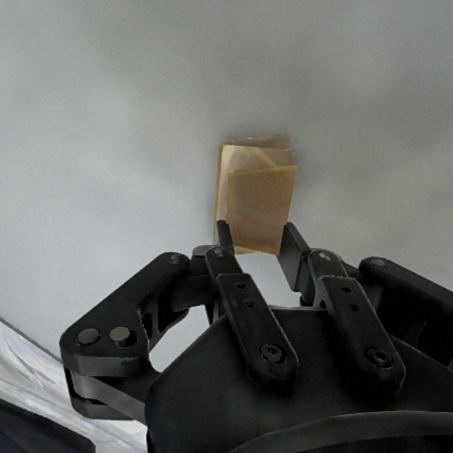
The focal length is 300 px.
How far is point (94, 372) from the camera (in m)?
0.078
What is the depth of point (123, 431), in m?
0.287
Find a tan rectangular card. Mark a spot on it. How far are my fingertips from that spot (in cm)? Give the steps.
Where the fingertips would meet: at (252, 236), depth: about 17.0 cm
Tan rectangular card: at (264, 187), depth: about 15.1 cm
Ahead = object depth - fingertip depth = 15.1 - 17.0 = -1.9 cm
Right of the fingertips: about 0.2 cm
Down from the fingertips: about -2.4 cm
Straight-line distance = sqrt(ahead^2 + right^2 + down^2) = sqrt((-1.9)^2 + 0.2^2 + (-2.4)^2) = 3.1 cm
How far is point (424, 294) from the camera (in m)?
0.100
